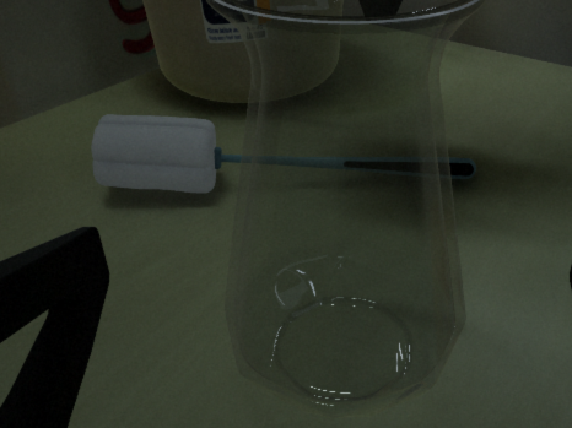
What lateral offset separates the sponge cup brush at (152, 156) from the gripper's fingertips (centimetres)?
12.0 cm to the left.
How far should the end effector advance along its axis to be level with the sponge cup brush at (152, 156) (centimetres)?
Around 23.2 cm.
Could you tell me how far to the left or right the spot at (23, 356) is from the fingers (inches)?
6.0 in to the left.
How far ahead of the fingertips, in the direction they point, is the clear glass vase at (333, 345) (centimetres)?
Around 5.4 cm.
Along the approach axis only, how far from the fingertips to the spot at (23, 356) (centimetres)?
Around 10.2 cm.
